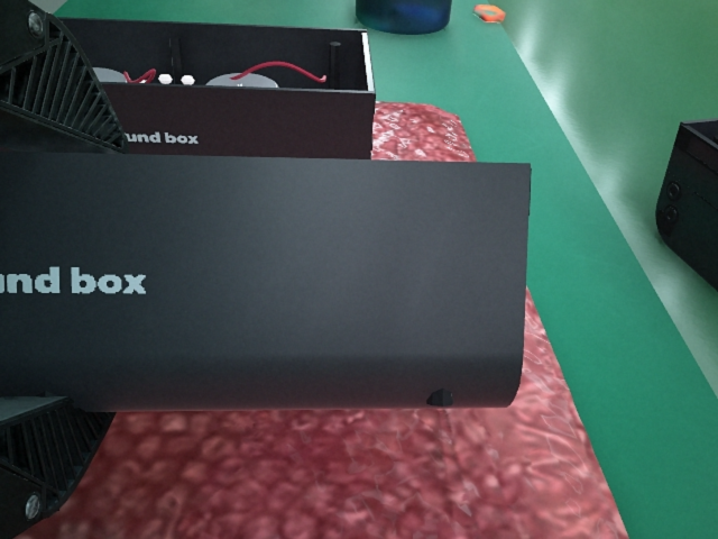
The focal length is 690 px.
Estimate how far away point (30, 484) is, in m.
0.14
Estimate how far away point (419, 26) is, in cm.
59.3
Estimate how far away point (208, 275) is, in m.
0.15
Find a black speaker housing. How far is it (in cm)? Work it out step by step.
Position in the image: (285, 288)
Opposite edges: (260, 409), (266, 157)
Size in the image = sqrt((266 - 260)^2 + (409 - 157)^2) = 252 px
Physical size ≈ 5.9 cm
Distance = focal length * physical size / size in the image = 690 * 5.9 / 252 = 16.2 cm
